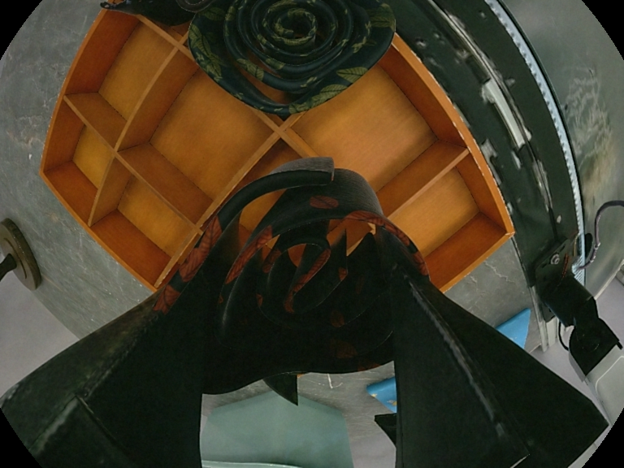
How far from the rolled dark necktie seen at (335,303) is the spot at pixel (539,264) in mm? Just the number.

302

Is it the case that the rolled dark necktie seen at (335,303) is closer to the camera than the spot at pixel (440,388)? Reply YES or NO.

NO

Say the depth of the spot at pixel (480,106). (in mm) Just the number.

151

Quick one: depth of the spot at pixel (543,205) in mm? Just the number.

190

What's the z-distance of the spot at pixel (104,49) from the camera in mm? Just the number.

105

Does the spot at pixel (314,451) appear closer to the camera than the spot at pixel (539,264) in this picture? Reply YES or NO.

NO

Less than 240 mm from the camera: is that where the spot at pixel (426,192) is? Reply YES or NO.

YES

